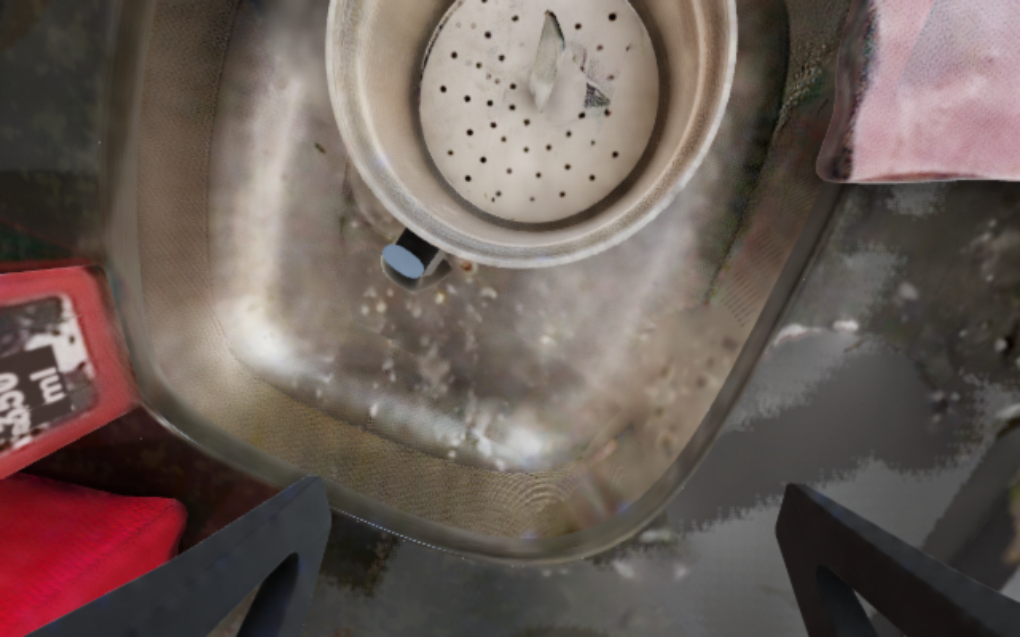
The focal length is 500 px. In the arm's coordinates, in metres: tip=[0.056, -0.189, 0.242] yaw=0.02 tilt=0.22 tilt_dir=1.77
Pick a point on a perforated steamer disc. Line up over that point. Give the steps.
Perforated steamer disc: pixel (494, 113)
Spot straight below the gripper: (553, 296)
Error right in the image ≈ -0.030 m
Error up in the image ≈ 0.106 m
Image right, in the arm's axes = (cos(yaw), sin(yaw)) = (cos(0.02), sin(0.02)) = (1.000, 0.020)
Image up, in the arm's axes = (-sin(yaw), cos(yaw)) = (-0.020, 1.000)
Move = error right × image right + error up × image up = -0.030 × (1.000, 0.020) + 0.106 × (-0.020, 1.000) = (-0.032, 0.105) m
Target = tip + move = (0.056, -0.189) + (-0.032, 0.105) = (0.024, -0.084) m
Length of the move = √((-0.032)² + 0.105²) = 0.110 m
Lined up before the move (within 0.02 m)? 0.110 ≥ 0.02, so no
